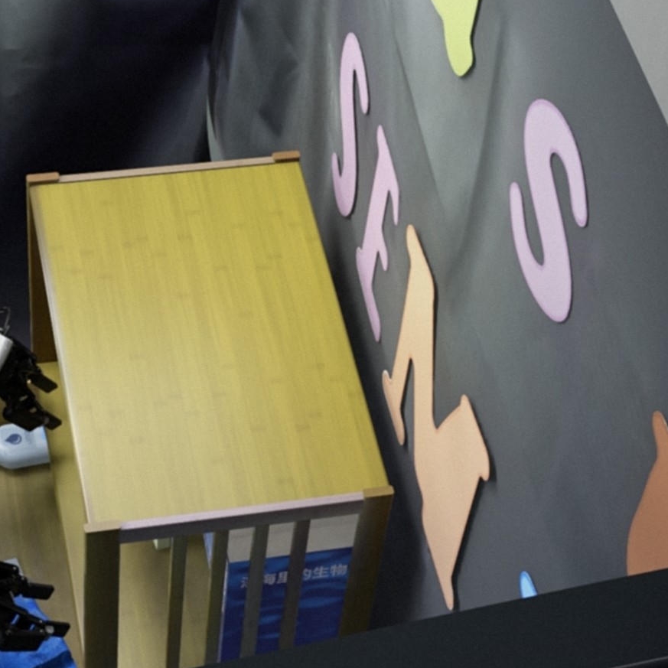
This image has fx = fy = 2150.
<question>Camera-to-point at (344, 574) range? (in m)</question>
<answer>2.77 meters</answer>
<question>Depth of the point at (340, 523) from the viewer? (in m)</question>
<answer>2.76 meters</answer>
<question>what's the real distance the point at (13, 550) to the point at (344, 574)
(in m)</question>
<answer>0.61 meters</answer>
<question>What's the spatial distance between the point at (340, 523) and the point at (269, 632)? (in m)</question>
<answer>0.20 meters</answer>
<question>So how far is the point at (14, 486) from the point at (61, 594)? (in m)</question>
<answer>0.21 meters</answer>
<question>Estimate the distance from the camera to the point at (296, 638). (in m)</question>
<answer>2.87 meters</answer>
